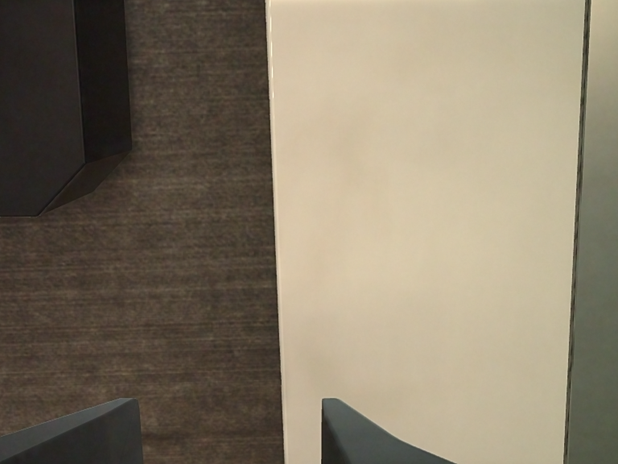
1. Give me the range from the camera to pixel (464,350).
approximately 243 mm
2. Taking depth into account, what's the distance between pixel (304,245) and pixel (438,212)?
approximately 48 mm
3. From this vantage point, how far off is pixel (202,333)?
approximately 1074 mm
